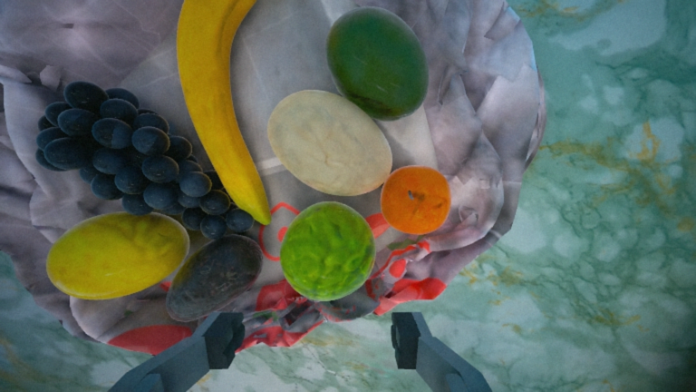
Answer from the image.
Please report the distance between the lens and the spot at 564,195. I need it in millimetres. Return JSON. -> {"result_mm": 191}
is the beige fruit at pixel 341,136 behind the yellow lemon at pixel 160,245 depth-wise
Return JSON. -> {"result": false}
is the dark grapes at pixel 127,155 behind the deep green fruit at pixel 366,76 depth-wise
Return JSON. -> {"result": true}
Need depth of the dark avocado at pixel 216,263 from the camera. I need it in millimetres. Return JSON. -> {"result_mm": 152}
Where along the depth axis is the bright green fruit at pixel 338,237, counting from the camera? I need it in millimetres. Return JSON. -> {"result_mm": 133}
